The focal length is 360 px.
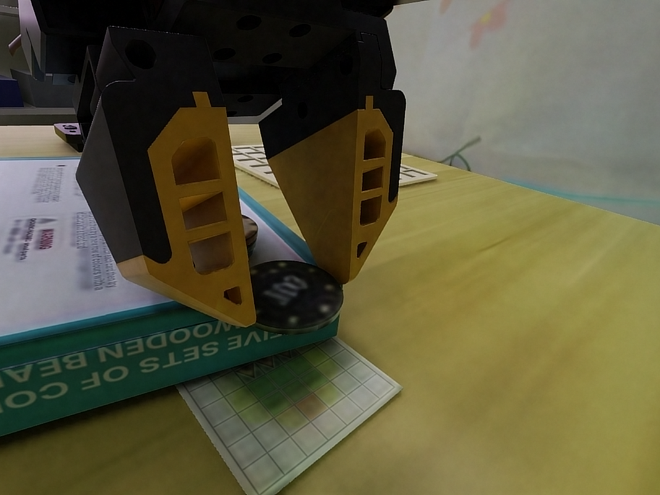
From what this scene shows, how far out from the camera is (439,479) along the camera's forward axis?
0.376ft

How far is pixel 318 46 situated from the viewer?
109 millimetres

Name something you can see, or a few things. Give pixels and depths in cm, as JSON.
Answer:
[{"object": "black poker chip", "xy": [304, 298], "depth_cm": 12.5}, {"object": "teal game box", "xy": [185, 359], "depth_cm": 12.8}]

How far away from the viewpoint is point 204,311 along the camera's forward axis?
0.108 m

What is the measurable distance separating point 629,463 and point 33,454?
0.651 feet

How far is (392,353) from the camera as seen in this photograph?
0.165m

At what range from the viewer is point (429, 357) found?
0.542 feet

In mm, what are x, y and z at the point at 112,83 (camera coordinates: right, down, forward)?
(-42, -32, 68)

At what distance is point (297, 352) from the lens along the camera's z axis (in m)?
0.156

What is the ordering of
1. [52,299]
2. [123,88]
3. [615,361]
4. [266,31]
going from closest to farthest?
[123,88], [266,31], [52,299], [615,361]

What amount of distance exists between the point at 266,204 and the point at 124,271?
0.223m

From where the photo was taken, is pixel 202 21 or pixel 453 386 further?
pixel 453 386

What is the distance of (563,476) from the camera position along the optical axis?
0.120 m

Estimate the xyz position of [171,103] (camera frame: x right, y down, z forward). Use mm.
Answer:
(-34, -31, 75)

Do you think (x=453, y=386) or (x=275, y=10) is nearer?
(x=275, y=10)

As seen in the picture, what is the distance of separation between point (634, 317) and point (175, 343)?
256 millimetres

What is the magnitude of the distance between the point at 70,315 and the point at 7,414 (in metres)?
0.033

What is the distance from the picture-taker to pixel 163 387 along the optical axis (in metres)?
0.134
